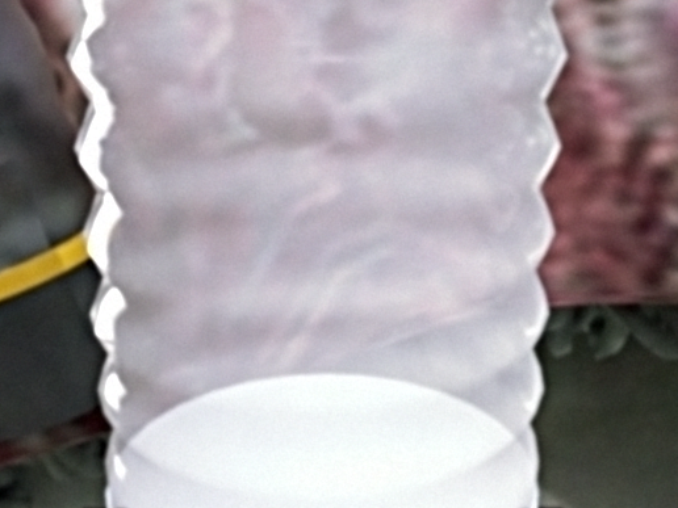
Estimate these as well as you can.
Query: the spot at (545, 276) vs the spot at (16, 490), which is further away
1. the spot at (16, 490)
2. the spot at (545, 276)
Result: 1.
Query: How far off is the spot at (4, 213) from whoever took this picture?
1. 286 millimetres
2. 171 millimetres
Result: 2.
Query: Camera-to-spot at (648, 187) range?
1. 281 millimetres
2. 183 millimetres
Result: 2.
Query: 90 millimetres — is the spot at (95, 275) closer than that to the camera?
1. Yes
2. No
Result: 2.
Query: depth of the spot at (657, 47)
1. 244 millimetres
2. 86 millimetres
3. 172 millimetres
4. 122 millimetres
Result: 3.
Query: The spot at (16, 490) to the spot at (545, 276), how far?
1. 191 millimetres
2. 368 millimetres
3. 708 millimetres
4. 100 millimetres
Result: 1.
